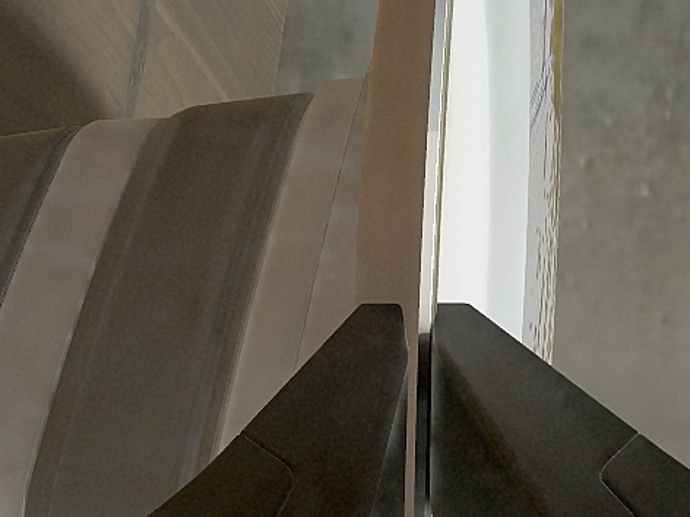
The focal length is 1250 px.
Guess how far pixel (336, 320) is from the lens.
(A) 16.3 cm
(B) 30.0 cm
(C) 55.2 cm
(B) 30.0 cm
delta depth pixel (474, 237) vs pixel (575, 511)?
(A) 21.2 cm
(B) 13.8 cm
(A) 21.2 cm
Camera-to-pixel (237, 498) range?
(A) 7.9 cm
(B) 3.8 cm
(A) 7.9 cm
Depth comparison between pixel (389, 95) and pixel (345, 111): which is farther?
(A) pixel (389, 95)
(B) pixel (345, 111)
(B) pixel (345, 111)
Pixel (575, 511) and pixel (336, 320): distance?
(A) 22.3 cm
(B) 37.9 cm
(A) 22.3 cm
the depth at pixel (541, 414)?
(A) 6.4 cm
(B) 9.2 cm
(B) 9.2 cm
